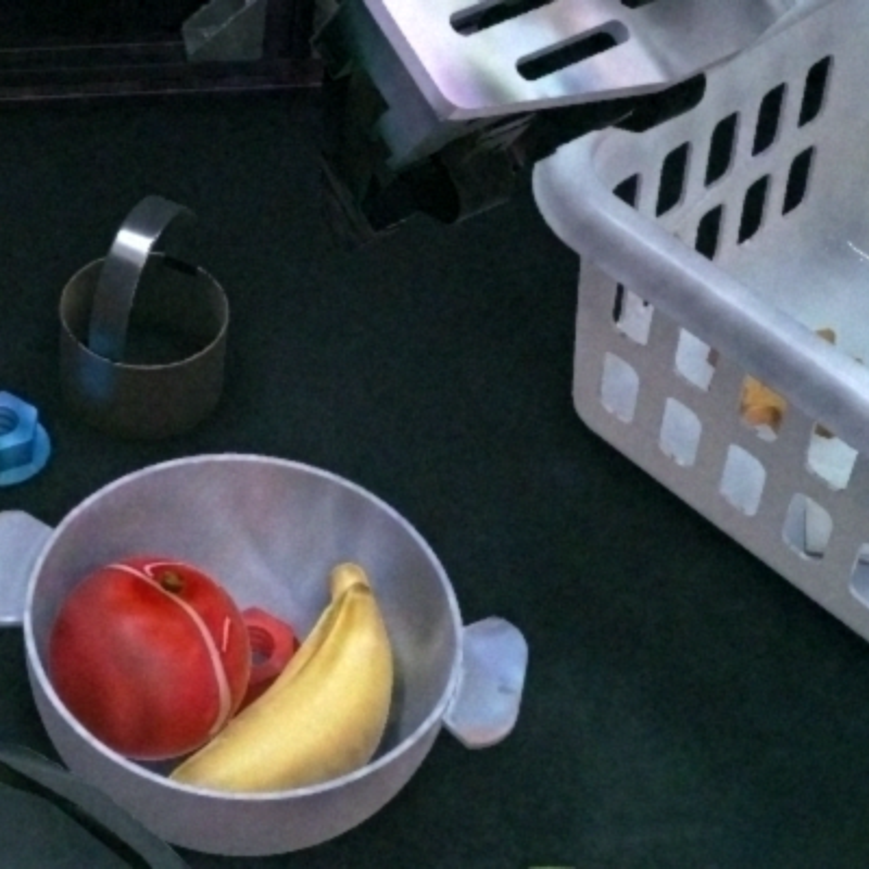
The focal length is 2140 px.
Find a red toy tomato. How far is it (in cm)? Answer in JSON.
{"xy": [159, 633], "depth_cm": 57.0}
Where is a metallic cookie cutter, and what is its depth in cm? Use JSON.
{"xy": [183, 385], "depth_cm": 68.5}
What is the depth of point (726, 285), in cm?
59.5
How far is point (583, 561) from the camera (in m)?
0.68
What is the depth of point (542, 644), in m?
0.65
